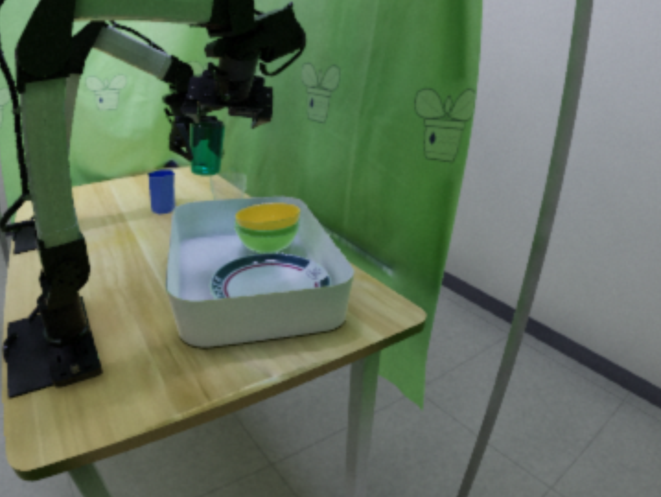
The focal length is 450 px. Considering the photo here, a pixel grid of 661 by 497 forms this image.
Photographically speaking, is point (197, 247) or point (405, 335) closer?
point (405, 335)

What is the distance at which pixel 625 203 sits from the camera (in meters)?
1.376

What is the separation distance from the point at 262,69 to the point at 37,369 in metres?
0.517

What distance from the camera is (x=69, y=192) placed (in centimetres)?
47.6

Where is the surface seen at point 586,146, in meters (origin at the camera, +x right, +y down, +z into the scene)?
(0.963, -0.398, 1.463)

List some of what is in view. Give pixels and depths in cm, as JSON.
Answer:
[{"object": "blue hexagonal cup", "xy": [161, 179], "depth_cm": 95.7}, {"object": "yellow bowl", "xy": [275, 210], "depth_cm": 85.4}, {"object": "green cup", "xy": [212, 137], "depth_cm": 85.0}]

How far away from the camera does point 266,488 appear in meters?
1.136

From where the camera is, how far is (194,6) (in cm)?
48.4

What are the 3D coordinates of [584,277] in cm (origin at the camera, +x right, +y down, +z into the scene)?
(101.6, 11.5, 158.0)

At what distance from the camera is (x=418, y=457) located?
1249 millimetres

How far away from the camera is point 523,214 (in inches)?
69.89

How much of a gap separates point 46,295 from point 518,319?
651mm

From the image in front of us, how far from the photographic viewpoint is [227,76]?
591 mm

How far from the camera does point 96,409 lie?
1.456 feet

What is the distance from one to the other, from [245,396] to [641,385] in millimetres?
1661

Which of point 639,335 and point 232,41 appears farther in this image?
point 639,335

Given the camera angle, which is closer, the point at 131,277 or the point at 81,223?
the point at 131,277

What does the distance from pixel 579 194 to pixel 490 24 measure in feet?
2.748
